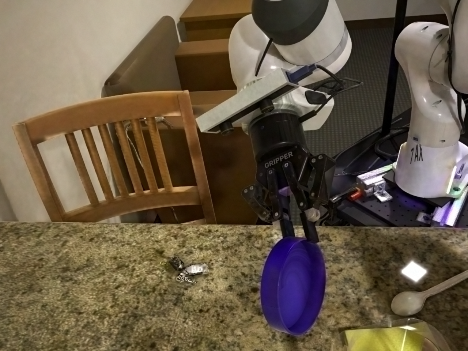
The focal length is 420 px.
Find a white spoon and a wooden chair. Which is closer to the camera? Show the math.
White spoon: at (401, 306), depth ≈ 61.3 cm
Wooden chair: at (29, 147), depth ≈ 111.7 cm
Depths: 61.3 < 111.7
Closer: white spoon
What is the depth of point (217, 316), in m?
0.646
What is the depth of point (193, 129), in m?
1.159
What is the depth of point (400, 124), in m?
1.405
